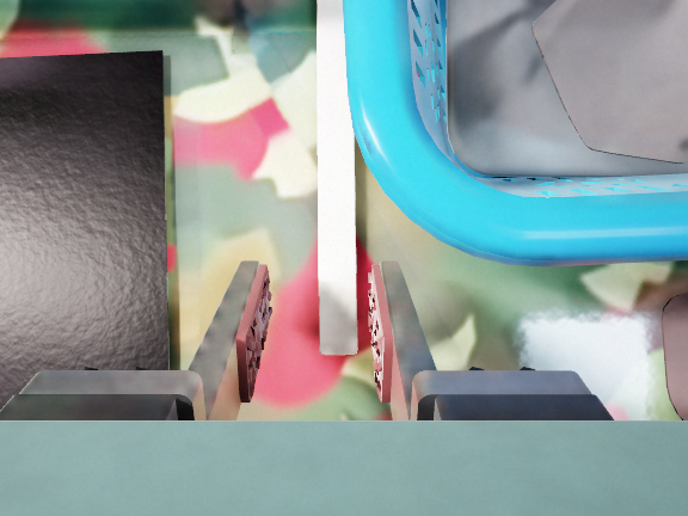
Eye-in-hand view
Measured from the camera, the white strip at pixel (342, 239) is 0.17 m away.
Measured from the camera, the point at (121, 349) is 0.17 m away.
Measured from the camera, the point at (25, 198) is 0.17 m away.
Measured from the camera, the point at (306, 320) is 0.17 m away.
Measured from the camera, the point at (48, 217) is 0.17 m away.
